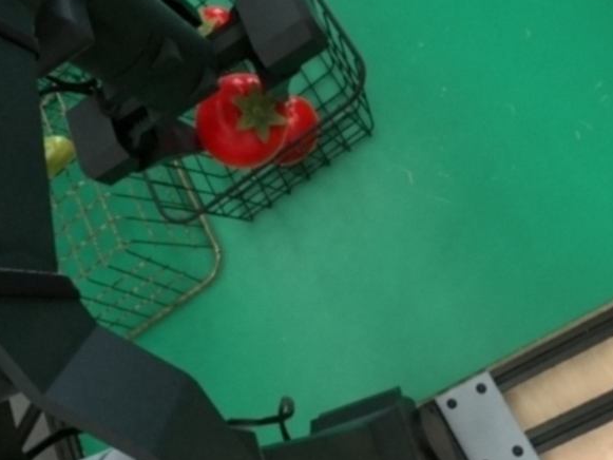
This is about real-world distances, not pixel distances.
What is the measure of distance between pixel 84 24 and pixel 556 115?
0.424m

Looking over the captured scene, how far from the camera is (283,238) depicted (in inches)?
25.28

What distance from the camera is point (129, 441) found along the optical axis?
16.0 cm

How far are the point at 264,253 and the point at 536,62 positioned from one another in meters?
0.316

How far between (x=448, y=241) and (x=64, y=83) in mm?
363

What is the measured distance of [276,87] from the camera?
1.320ft

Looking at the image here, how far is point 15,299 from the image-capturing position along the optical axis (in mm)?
164

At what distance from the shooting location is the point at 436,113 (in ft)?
1.978

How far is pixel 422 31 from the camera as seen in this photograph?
626 mm

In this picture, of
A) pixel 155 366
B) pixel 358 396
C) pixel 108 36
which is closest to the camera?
pixel 155 366

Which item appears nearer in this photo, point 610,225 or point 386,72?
point 610,225

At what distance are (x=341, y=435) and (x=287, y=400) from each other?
10.8cm

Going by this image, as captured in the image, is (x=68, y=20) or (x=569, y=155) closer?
(x=68, y=20)

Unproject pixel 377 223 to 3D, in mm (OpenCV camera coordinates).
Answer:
(68, -6, 605)

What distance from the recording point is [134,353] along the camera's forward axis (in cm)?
18.7

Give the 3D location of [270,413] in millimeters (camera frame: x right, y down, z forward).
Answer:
(-36, 182, 609)

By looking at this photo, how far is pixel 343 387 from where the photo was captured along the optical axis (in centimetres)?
58.5
